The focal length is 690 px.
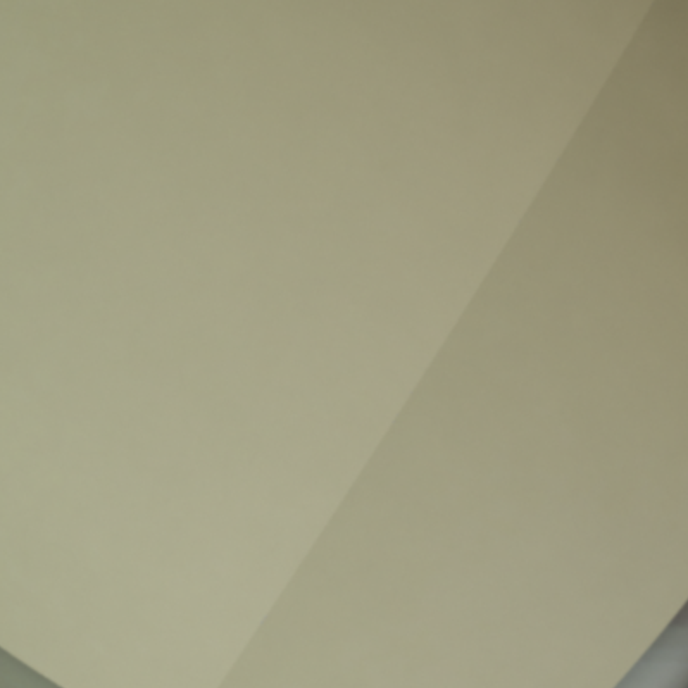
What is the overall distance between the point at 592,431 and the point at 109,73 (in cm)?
20.2

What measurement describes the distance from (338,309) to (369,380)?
25 millimetres

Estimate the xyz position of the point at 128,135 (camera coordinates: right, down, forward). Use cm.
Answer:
(-7.2, -6.8, 21.2)

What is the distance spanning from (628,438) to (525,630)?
8.2 centimetres

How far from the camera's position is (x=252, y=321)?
0.723 feet

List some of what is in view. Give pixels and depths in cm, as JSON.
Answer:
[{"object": "beige folder cover", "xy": [238, 306], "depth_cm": 22.0}]

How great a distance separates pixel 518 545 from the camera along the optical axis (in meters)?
0.228

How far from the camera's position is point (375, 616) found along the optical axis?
238 mm

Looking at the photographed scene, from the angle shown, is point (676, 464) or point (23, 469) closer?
point (676, 464)

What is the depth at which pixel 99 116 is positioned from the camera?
21.2 cm

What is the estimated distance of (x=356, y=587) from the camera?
23.6cm

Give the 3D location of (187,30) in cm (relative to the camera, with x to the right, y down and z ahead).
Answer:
(-5.3, -10.1, 20.4)

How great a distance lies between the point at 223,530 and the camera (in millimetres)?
236

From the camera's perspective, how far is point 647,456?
218 millimetres

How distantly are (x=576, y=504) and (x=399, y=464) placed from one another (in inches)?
2.51

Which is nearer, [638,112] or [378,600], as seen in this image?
[638,112]

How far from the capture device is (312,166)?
210mm

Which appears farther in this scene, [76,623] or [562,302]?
[76,623]
